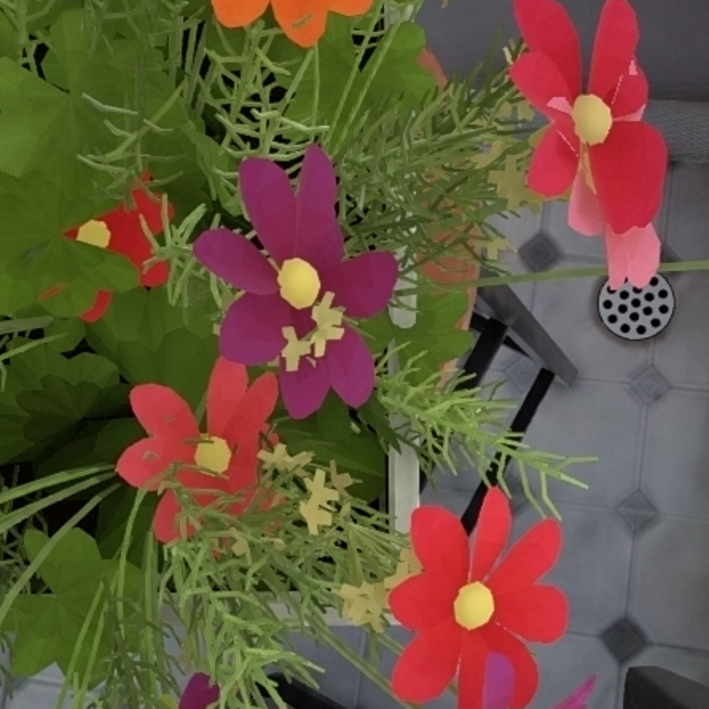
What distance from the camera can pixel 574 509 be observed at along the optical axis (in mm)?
1063

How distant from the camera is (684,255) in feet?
3.59

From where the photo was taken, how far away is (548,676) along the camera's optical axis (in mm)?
1034

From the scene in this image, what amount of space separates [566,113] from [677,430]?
979mm

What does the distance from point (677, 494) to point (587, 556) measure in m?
0.12

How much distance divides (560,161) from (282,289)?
40 mm

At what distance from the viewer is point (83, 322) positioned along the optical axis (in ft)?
0.80

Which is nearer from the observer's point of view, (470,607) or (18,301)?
(470,607)

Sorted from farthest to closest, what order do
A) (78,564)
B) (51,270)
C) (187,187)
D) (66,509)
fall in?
(66,509), (187,187), (78,564), (51,270)

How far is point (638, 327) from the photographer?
42.82 inches

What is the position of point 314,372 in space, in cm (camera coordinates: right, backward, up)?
(-0.5, -13.7, -0.2)

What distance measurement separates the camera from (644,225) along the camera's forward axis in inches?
5.71

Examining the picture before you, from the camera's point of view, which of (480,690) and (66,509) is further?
(66,509)

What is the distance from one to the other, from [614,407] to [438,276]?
713mm

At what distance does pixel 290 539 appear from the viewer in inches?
8.20

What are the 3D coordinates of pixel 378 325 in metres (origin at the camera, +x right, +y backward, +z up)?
(0.006, -0.230, 0.006)

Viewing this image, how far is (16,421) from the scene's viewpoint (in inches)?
9.60

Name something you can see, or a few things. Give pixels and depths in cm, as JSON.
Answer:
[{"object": "potted flowers", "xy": [212, 348], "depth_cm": 23.4}]
